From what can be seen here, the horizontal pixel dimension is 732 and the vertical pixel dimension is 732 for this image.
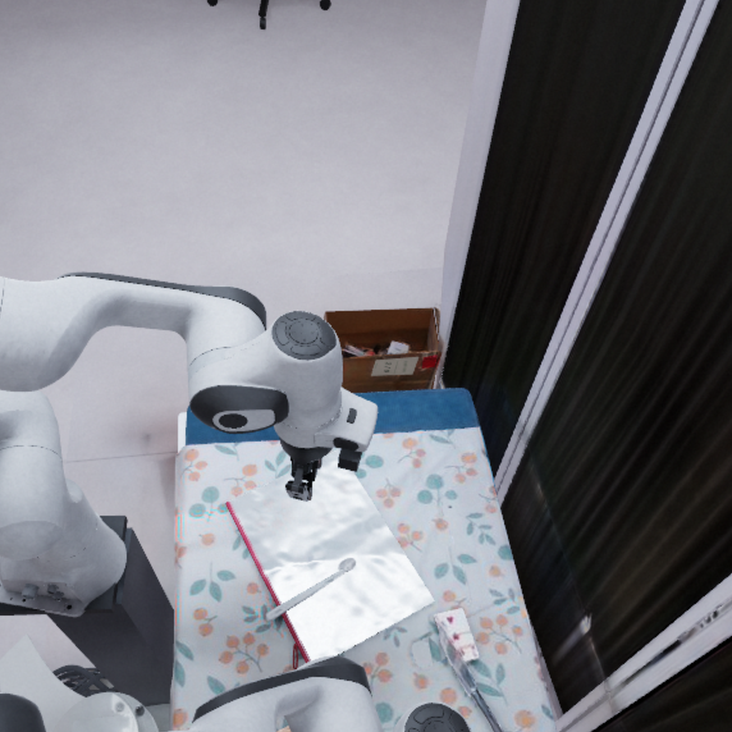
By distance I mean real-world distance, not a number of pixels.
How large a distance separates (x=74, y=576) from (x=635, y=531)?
93.8cm

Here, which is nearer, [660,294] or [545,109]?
[660,294]

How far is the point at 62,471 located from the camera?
0.979 m

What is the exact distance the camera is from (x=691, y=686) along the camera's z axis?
119.5cm

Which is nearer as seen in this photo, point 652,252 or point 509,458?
point 652,252

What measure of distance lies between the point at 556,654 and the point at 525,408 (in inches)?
23.60

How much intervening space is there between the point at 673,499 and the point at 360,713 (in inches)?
25.02

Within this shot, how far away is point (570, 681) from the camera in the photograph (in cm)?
168.7

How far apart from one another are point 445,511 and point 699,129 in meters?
0.733

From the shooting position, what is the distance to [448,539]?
1317 millimetres

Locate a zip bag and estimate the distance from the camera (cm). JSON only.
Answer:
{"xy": [380, 586], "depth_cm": 125.7}

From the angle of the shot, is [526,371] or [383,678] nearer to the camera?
[383,678]

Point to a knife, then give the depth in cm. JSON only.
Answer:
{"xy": [443, 636], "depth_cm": 119.8}

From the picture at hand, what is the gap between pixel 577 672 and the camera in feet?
5.361

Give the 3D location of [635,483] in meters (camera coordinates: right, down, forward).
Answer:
(0.453, 0.199, 1.271)

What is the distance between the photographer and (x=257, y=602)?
1232mm

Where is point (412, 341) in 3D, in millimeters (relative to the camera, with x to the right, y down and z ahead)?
(149, -80, 2415)

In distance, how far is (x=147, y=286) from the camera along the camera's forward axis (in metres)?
0.824

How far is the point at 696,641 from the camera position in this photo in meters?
1.131
